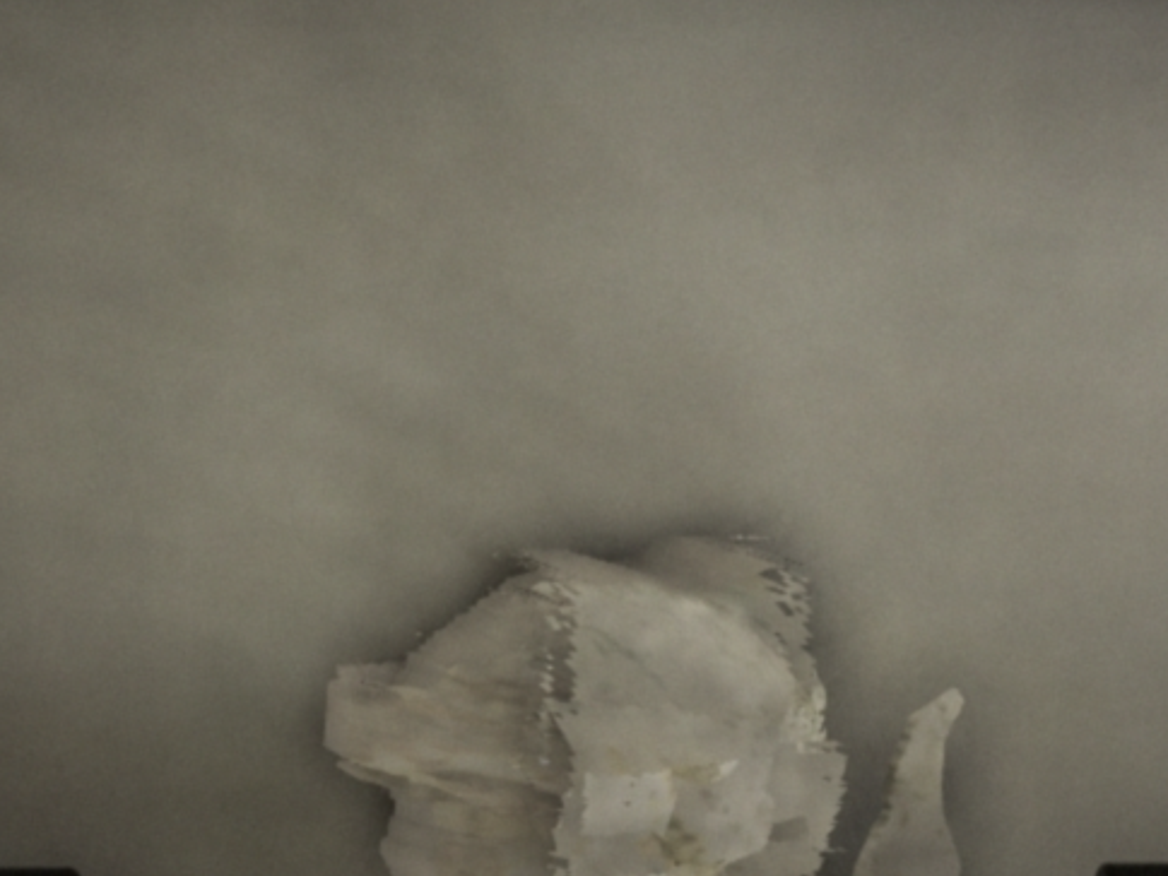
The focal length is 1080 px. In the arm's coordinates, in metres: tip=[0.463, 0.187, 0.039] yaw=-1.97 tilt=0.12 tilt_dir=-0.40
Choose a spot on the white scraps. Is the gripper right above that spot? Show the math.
White scraps: pixel (509, 764)
Spot straight below the gripper: (596, 834)
Offset right in the image ≈ -0.008 m
Offset up in the image ≈ 0.006 m
Image right, in the arm's axes = (cos(yaw), sin(yaw)) = (cos(-1.97), sin(-1.97)) = (-0.389, -0.921)
Image up, in the arm's axes = (-sin(yaw), cos(yaw)) = (0.921, -0.389)
Move = offset right × image right + offset up × image up = -0.008 × (-0.389, -0.921) + 0.006 × (0.921, -0.389) = (0.009, 0.005) m
Goal = tip + move = (0.463, 0.187) + (0.009, 0.005) = (0.472, 0.192) m
Distance to move = √(0.009² + 0.005²) = 0.010 m
Lined up (within 0.02 m)? 0.010 < 0.02, so yes
